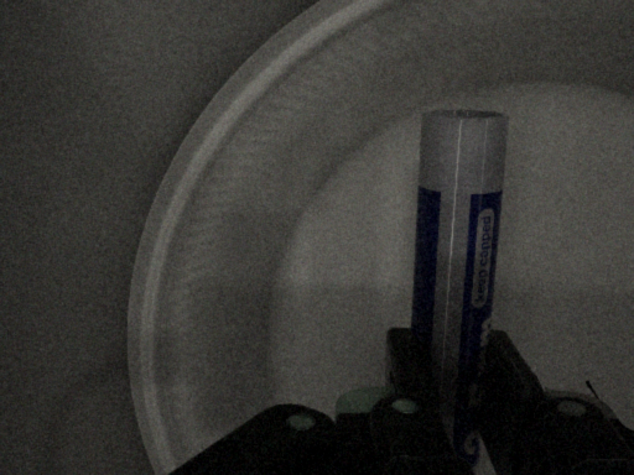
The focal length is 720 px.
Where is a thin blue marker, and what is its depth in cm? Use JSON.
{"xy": [460, 248], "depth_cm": 14.9}
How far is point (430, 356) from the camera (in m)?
0.16
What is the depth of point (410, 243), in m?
0.21
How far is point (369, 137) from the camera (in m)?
0.20
